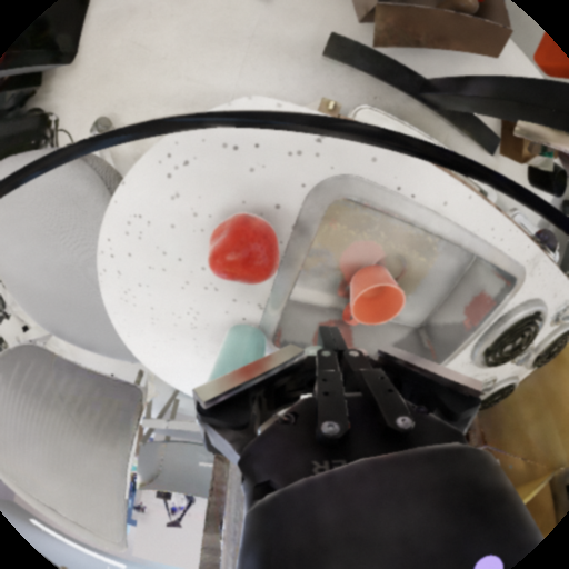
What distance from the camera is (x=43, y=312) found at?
0.37m

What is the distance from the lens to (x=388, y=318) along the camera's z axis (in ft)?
0.83

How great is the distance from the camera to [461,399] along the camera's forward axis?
0.08 metres

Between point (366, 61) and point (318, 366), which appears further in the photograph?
point (366, 61)

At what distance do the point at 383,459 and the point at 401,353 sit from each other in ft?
0.28

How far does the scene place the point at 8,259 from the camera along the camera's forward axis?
0.906 feet

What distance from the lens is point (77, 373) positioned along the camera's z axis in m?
0.42

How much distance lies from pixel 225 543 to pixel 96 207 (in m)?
0.43

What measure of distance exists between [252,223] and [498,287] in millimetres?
264

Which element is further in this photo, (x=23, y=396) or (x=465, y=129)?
(x=465, y=129)

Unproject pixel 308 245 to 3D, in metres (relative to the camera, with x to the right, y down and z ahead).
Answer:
(0.016, -0.026, 0.164)

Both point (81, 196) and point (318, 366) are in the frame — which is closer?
point (318, 366)

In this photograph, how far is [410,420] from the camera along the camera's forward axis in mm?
67

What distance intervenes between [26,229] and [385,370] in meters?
0.50

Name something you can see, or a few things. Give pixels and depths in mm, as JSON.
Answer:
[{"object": "red fruit toy", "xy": [229, 257], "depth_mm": 128}, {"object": "red cup", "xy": [387, 299], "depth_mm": 264}]

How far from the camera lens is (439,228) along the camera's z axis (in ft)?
0.49

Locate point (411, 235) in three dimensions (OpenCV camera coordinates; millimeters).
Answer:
(129, -50, 229)

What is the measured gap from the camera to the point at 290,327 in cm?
26.2
